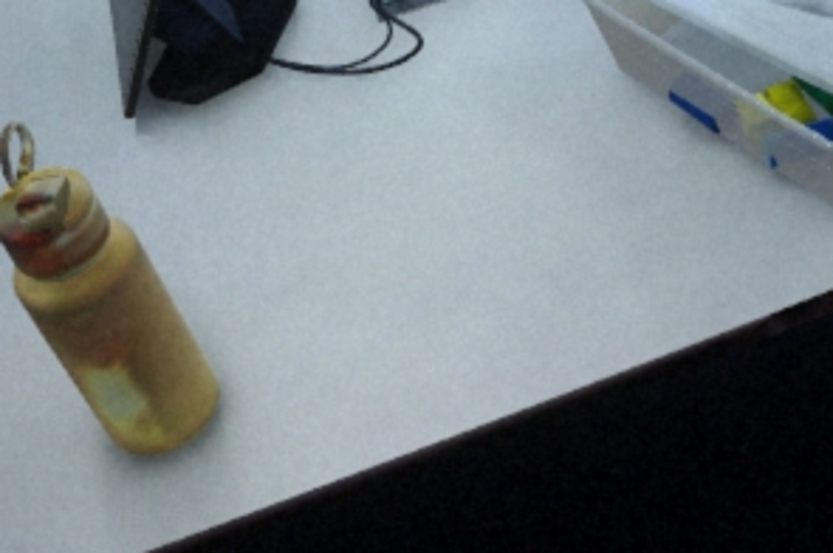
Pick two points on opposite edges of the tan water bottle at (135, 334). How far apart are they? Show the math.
True size ≈ 8.8 cm
Edge pixels: (68, 373), (177, 310)
Size in pixels = √((177 - 68)² + (373 - 310)²) = 126 px
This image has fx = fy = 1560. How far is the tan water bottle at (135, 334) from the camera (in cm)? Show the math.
Distance = focal length × true size / size in pixels = 1560 × 8.8 / 126 = 109.0 cm
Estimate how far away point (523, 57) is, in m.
1.496
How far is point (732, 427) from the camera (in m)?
2.056
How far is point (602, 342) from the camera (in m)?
1.237
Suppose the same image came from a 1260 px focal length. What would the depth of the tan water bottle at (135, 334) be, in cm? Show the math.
Distance = focal length × true size / size in pixels = 1260 × 8.8 / 126 = 88.0 cm
